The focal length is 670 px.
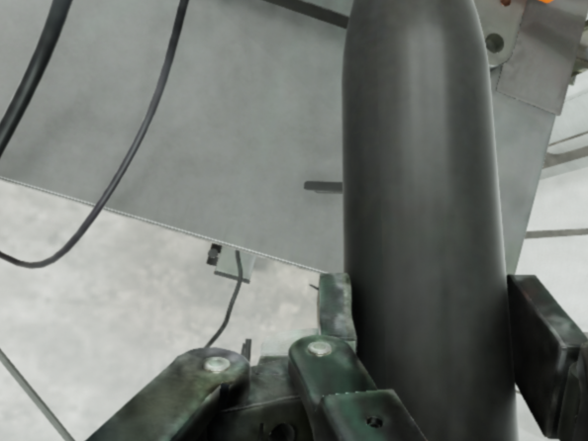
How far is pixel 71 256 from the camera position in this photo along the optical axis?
4.220 ft

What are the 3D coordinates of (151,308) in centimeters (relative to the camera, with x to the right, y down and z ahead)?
(-27.4, 17.1, 130.0)

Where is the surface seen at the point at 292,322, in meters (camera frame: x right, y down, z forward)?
(-0.002, 0.205, 1.334)

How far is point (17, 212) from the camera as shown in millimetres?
1279

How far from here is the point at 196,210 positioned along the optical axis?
1.189ft

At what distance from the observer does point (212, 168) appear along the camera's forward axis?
365mm

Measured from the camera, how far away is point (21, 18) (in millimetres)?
356

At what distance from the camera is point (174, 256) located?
1312 mm

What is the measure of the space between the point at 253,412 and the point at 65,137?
27.5 centimetres

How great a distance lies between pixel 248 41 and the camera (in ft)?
1.227

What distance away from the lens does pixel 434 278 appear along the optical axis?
14.6 centimetres

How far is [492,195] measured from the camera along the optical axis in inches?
6.24

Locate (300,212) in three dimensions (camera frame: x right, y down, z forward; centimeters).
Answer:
(0.4, -0.4, 37.1)
